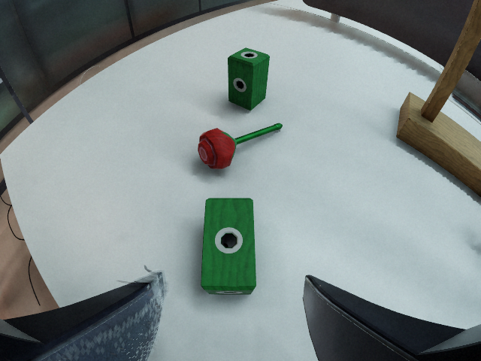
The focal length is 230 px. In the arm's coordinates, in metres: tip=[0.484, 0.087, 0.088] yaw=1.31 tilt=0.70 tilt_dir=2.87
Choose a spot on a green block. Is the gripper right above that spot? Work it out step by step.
Green block: pixel (221, 276)
Where the gripper would land: (234, 300)
Gap right in the image ≈ -0.007 m
Gap up in the image ≈ 0.011 m
Image right, in the arm's axes = (cos(yaw), sin(yaw)) = (cos(1.31), sin(1.31)) = (0.258, 0.966)
Image up, in the arm's axes = (-sin(yaw), cos(yaw)) = (-0.966, 0.258)
Move = gap right × image right + gap up × image up = -0.007 × (0.258, 0.966) + 0.011 × (-0.966, 0.258) = (-0.012, -0.004) m
New position = tip + move = (0.484, 0.087) + (-0.012, -0.004) = (0.472, 0.083) m
Distance to move = √((-0.012)² + (-0.004)²) = 0.013 m
Lined up (within 0.02 m)? 0.013 < 0.02, so yes
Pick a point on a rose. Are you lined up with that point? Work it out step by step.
Rose: pixel (217, 152)
Where the gripper would land: (234, 300)
Gap right in the image ≈ -0.014 m
Gap up in the image ≈ 0.095 m
Image right, in the arm's axes = (cos(yaw), sin(yaw)) = (cos(1.31), sin(1.31)) = (0.258, 0.966)
Image up, in the arm's axes = (-sin(yaw), cos(yaw)) = (-0.966, 0.258)
Move = gap right × image right + gap up × image up = -0.014 × (0.258, 0.966) + 0.095 × (-0.966, 0.258) = (-0.095, 0.011) m
New position = tip + move = (0.484, 0.087) + (-0.095, 0.011) = (0.389, 0.098) m
Distance to move = √((-0.095)² + 0.011²) = 0.096 m
Lined up (within 0.02 m)? 0.096 ≥ 0.02, so no
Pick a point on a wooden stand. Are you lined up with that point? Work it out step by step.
Wooden stand: pixel (414, 118)
Where the gripper would land: (234, 300)
Gap right in the image ≈ 0.184 m
Gap up in the image ≈ 0.148 m
Image right, in the arm's axes = (cos(yaw), sin(yaw)) = (cos(1.31), sin(1.31)) = (0.258, 0.966)
Image up, in the arm's axes = (-sin(yaw), cos(yaw)) = (-0.966, 0.258)
Move = gap right × image right + gap up × image up = 0.184 × (0.258, 0.966) + 0.148 × (-0.966, 0.258) = (-0.095, 0.216) m
New position = tip + move = (0.484, 0.087) + (-0.095, 0.216) = (0.389, 0.303) m
Distance to move = √((-0.095)² + 0.216²) = 0.236 m
Lined up (within 0.02 m)? 0.236 ≥ 0.02, so no
